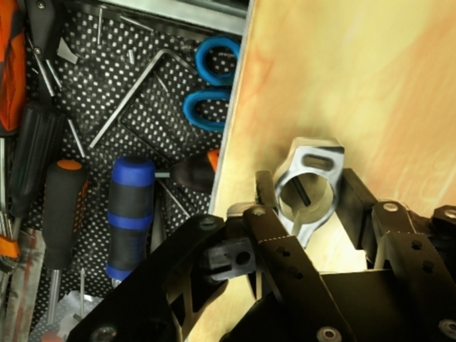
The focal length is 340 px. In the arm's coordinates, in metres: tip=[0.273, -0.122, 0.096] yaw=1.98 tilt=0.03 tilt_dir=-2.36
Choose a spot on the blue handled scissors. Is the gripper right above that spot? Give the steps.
Blue handled scissors: pixel (213, 42)
Spot straight below the gripper: (298, 178)
Gap right in the picture ≈ -0.048 m
Gap up in the picture ≈ 0.062 m
Picture right, in the arm's axes = (cos(yaw), sin(yaw)) = (cos(1.98), sin(1.98)) = (-0.398, 0.917)
Picture up, in the arm's axes = (-sin(yaw), cos(yaw)) = (-0.917, -0.398)
Move = gap right × picture right + gap up × picture up = -0.048 × (-0.398, 0.917) + 0.062 × (-0.917, -0.398) = (-0.038, -0.069) m
Target = tip + move = (0.273, -0.122) + (-0.038, -0.069) = (0.235, -0.191) m
Length of the move = √((-0.038)² + (-0.069)²) = 0.079 m
Lined up (within 0.02 m)? 0.079 ≥ 0.02, so no
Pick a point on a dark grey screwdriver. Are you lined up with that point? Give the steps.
Dark grey screwdriver: pixel (61, 225)
Spot straight below the gripper: (298, 178)
Gap right in the picture ≈ -0.182 m
Gap up in the picture ≈ -0.075 m
Picture right, in the arm's axes = (cos(yaw), sin(yaw)) = (cos(1.98), sin(1.98)) = (-0.398, 0.917)
Picture up, in the arm's axes = (-sin(yaw), cos(yaw)) = (-0.917, -0.398)
Move = gap right × picture right + gap up × picture up = -0.182 × (-0.398, 0.917) + (-0.075) × (-0.917, -0.398) = (0.141, -0.137) m
Target = tip + move = (0.273, -0.122) + (0.141, -0.137) = (0.414, -0.259) m
Length of the move = √(0.141² + (-0.137)²) = 0.197 m
Lined up (within 0.02 m)? 0.197 ≥ 0.02, so no
